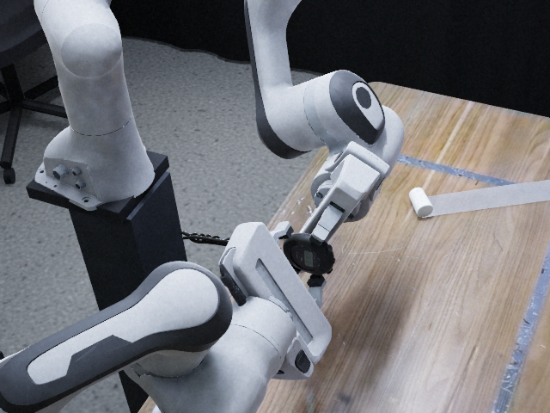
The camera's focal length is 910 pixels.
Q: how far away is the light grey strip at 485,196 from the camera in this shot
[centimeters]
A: 158cm
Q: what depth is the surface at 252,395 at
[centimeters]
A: 100cm
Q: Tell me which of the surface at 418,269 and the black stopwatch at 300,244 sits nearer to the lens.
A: the black stopwatch at 300,244
